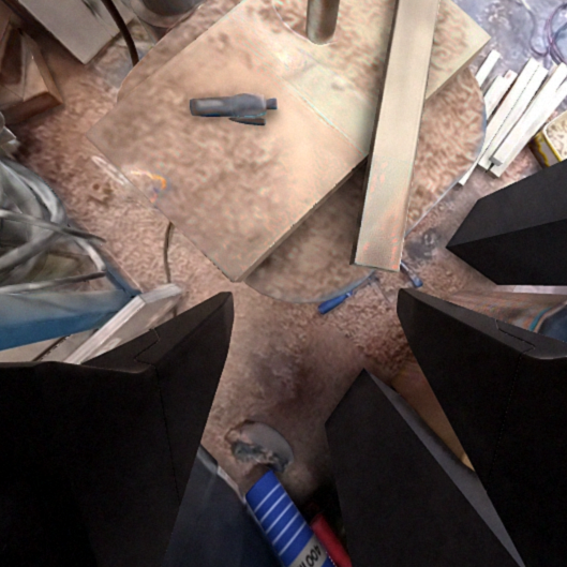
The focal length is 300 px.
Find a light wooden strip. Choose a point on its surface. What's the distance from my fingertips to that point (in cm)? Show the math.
Where the fingertips would meet: pixel (316, 304), depth ≈ 10.9 cm
Light wooden strip: pixel (398, 129), depth ≈ 19.0 cm
Ahead = object depth − fingertip depth = 19.0 − 10.9 = 8.1 cm
Right of the fingertips ≈ 5.6 cm
Down from the fingertips ≈ -9.5 cm
Total distance = √(ahead² + right² + down²) = √(8.1² + 5.6² + (-9.5)²) = 13.7 cm
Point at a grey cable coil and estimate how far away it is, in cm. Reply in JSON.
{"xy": [18, 217], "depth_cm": 35.0}
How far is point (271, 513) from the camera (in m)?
0.524
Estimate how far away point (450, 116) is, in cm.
22.9
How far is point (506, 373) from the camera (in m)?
0.061
